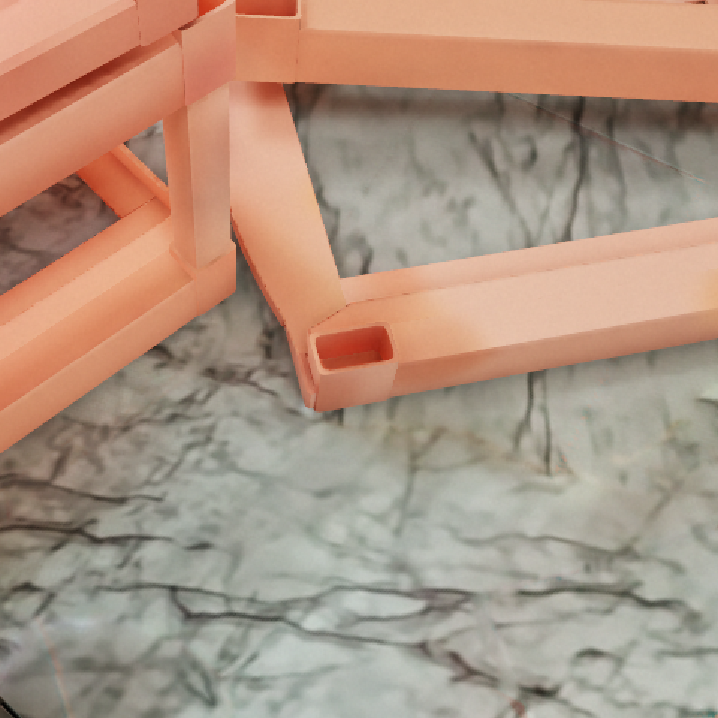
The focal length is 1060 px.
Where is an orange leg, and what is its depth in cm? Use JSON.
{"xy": [202, 202], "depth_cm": 48.8}
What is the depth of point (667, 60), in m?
0.565
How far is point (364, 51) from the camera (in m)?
0.560
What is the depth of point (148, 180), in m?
0.568
